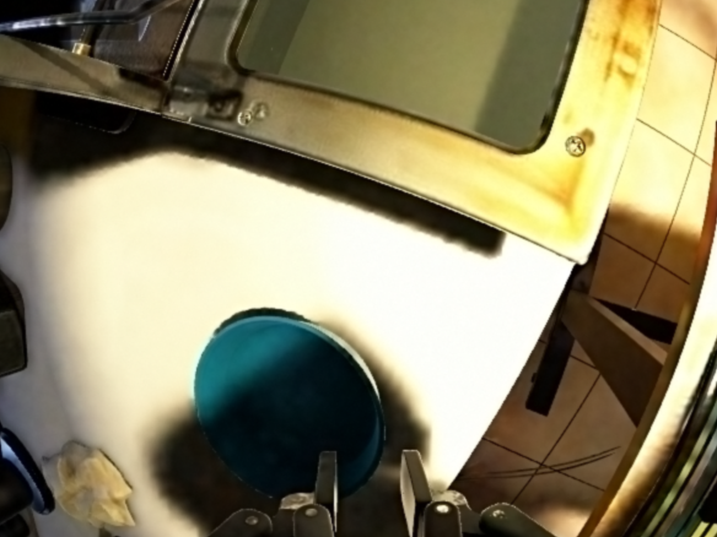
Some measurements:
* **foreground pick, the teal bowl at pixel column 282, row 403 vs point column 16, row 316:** the teal bowl at pixel column 282, row 403
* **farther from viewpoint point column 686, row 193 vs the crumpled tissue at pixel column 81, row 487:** point column 686, row 193
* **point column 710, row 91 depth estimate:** 82.4 cm
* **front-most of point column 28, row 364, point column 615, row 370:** point column 28, row 364
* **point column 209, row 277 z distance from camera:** 25.4 cm
